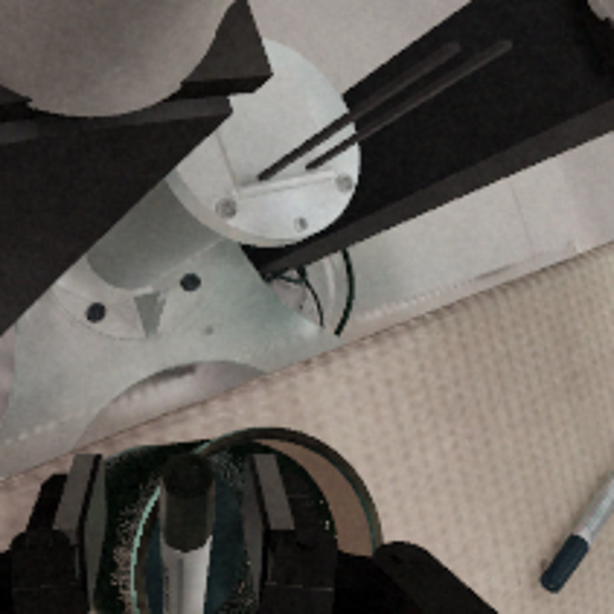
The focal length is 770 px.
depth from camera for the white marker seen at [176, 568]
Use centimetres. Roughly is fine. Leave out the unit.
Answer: 23
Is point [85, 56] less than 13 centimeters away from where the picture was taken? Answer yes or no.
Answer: no
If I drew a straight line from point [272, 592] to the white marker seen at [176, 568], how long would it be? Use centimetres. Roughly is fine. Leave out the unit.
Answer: 12
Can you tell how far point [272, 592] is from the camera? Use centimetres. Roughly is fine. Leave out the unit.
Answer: 12
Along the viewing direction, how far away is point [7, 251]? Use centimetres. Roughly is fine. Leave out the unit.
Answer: 51
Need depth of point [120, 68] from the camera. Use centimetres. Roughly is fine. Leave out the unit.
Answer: 29
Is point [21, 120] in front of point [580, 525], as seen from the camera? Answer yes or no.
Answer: yes
